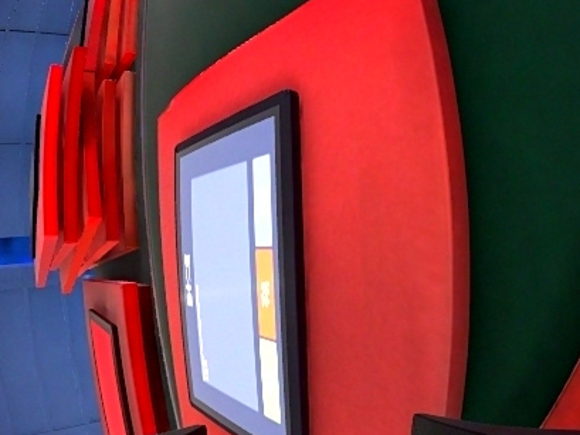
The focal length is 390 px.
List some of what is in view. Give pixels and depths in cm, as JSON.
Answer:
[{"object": "black tablet", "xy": [297, 235], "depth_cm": 21.7}, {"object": "tablet screen", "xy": [246, 180], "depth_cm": 25.0}, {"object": "red slab", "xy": [92, 16], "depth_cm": 54.8}]

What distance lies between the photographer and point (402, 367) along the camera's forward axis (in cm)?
16.9

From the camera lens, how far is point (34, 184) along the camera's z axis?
1.652 ft

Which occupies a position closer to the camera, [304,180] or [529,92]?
[529,92]

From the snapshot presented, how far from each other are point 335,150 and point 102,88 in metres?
0.476

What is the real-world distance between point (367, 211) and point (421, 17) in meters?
0.101

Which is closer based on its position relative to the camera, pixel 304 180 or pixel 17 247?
pixel 304 180

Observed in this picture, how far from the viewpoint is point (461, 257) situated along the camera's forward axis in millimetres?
159

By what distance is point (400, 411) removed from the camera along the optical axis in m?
0.167

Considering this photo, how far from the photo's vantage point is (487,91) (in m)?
0.159

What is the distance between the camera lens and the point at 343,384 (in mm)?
197

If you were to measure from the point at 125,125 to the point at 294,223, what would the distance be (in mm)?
419

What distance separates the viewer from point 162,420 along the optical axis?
1.497 ft

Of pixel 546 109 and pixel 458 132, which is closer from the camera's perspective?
pixel 546 109

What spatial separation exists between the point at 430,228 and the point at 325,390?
0.375 feet

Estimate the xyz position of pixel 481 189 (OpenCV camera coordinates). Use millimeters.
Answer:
(88, -15, 163)

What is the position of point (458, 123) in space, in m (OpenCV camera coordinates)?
(0.079, -0.046, 0.168)

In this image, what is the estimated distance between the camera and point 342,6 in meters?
0.200
